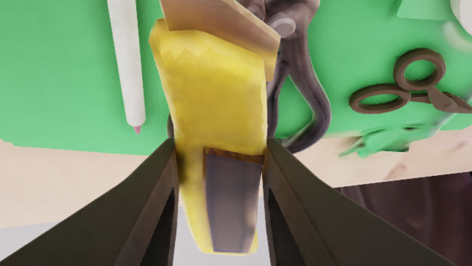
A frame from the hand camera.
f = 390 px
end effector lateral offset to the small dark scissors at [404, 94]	9 cm to the right
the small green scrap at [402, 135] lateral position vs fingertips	12 cm to the right
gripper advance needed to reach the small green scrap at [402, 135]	11 cm
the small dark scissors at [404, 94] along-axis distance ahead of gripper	8 cm
